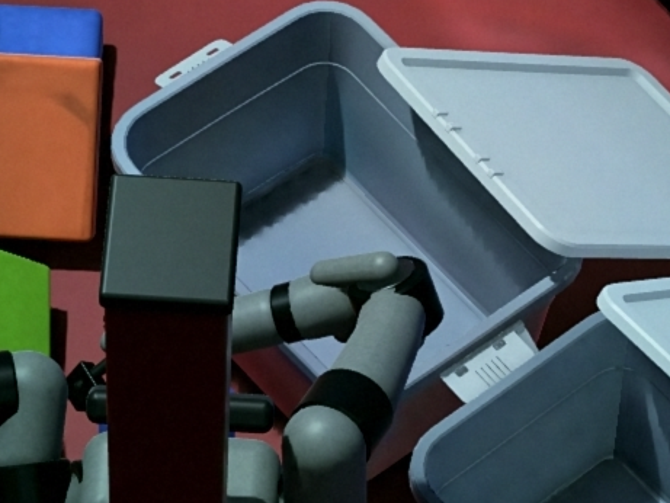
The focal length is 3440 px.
From the viewpoint of this photo, the grey bin lid at x=612, y=144 is 426 cm away.
The straight-line distance between the grey bin lid at x=612, y=144 and the surface at x=544, y=221 is 35 cm.
Taking depth into account, the surface at x=657, y=497 and the surface at x=429, y=163 are 49 cm apart.
